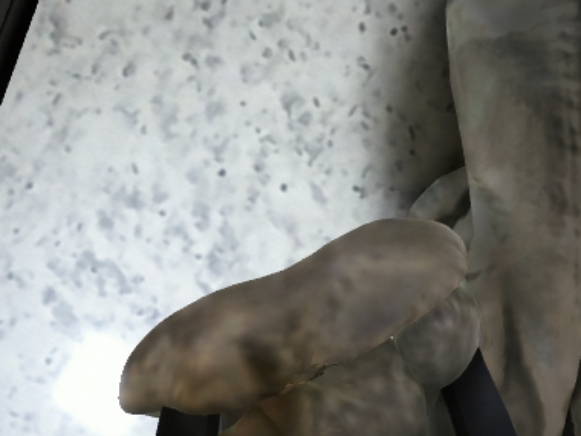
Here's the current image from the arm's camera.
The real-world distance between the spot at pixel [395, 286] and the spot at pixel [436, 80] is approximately 10.4 in.
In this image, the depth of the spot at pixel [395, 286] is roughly 4.8 in.
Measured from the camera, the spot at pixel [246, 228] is 15.2 in away.
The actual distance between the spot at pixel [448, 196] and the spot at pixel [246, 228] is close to 2.9 in.
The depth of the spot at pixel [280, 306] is 4.8 in.
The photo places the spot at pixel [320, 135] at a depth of 15.0 in.
